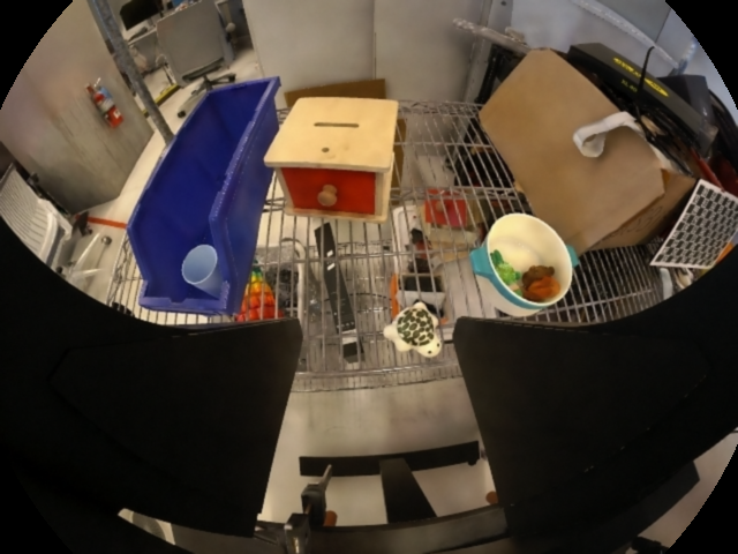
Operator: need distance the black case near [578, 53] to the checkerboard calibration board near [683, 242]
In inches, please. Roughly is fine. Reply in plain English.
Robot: roughly 15 inches
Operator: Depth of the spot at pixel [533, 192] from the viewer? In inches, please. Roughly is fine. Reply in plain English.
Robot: Its depth is about 16 inches.
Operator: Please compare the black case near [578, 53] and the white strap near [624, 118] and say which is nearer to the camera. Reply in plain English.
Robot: The white strap is closest.
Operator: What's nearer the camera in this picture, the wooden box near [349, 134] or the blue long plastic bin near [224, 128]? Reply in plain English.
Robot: Pretty sure it's the wooden box.
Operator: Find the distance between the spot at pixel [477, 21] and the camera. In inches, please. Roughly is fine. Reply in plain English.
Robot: Approximately 28 inches.
